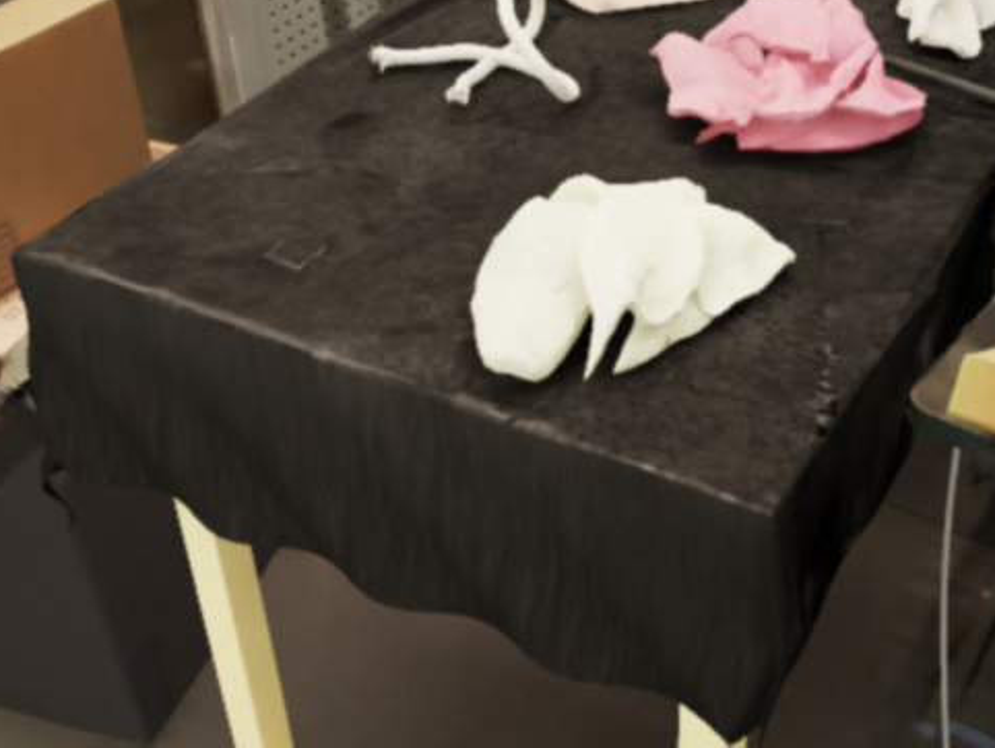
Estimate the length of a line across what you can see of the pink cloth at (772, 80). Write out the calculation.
Physical size ≈ 17.2 cm
Opposite edges: (671, 113), (877, 47)
Size in pixels = √((877 - 671)² + (113 - 47)²) = 216 px
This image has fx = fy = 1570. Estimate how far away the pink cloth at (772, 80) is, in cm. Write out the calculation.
Depth = focal length × physical size / size in pixels = 1570 × 17.2 / 216 = 125.0 cm
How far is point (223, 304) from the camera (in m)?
1.089
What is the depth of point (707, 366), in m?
1.021
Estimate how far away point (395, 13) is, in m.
1.453
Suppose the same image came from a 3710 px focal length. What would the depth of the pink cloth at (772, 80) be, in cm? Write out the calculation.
Depth = focal length × physical size / size in pixels = 3710 × 17.2 / 216 = 295.4 cm
